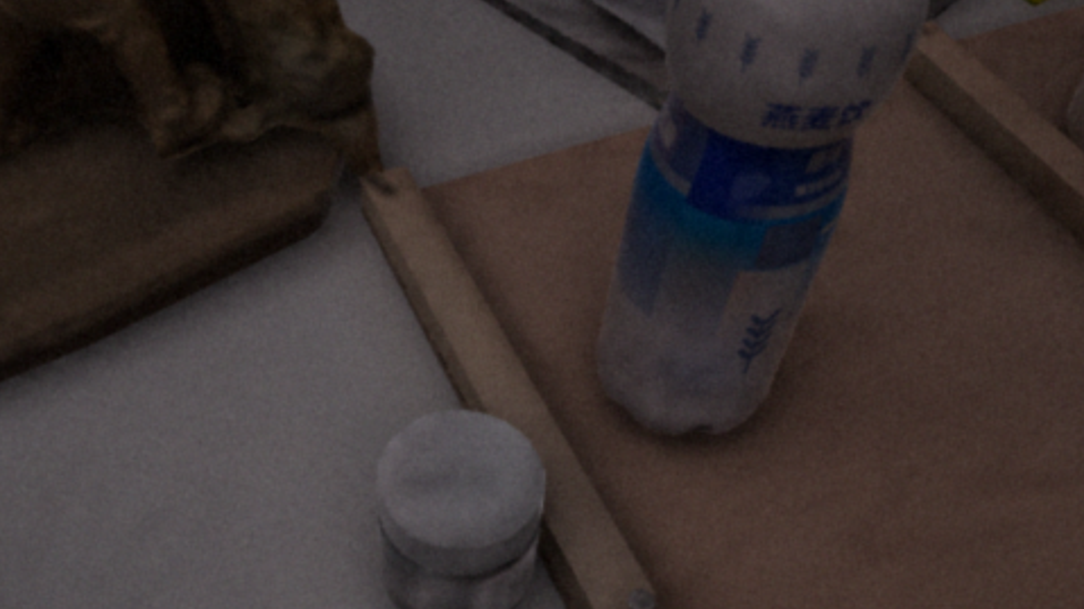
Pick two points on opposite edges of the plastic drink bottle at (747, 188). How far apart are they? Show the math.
Real size: about 5.9 cm
Endpoints: (638, 166), (841, 208)
Size in pixels = sqrt((841 - 638)^2 + (208 - 166)^2) = 207 px
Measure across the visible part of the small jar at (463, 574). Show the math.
Real size: about 4.8 cm
Endpoints: (380, 572), (531, 577)
Size in pixels = sqrt((531 - 380)^2 + (577 - 572)^2) = 151 px
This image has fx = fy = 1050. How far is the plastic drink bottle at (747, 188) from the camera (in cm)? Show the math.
Depth = focal length * real size / size in pixels = 1050 * 5.9 / 207 = 29.9 cm
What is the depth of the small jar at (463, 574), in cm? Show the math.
Depth = focal length * real size / size in pixels = 1050 * 4.8 / 151 = 33.4 cm
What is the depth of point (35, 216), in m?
0.414
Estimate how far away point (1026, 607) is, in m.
0.343
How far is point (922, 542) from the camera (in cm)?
35.7
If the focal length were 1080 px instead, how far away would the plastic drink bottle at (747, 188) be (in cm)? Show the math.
Depth = focal length * real size / size in pixels = 1080 * 5.9 / 207 = 30.8 cm
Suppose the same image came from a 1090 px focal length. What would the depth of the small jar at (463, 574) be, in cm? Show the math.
Depth = focal length * real size / size in pixels = 1090 * 4.8 / 151 = 34.6 cm
